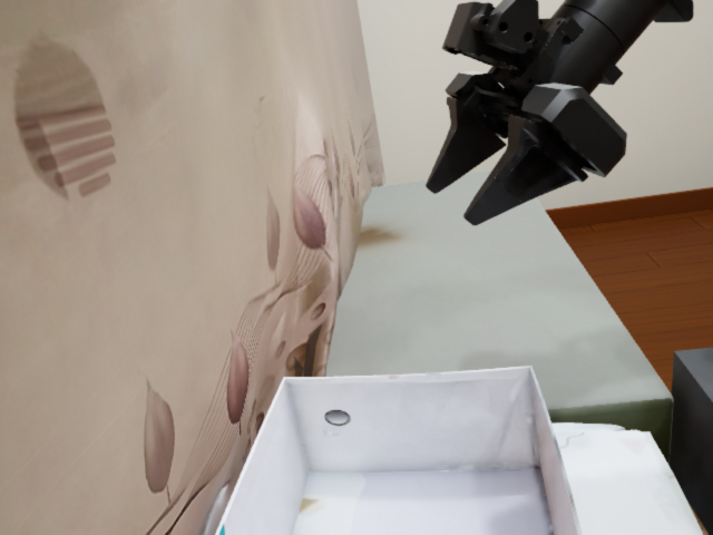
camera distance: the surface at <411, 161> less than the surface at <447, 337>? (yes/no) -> No
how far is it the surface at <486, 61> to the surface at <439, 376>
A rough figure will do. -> 0.25 m
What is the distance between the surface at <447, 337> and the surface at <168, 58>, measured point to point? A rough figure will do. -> 0.53 m
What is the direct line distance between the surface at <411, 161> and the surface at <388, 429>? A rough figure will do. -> 1.71 m
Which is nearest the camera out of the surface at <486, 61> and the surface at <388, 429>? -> The surface at <486, 61>
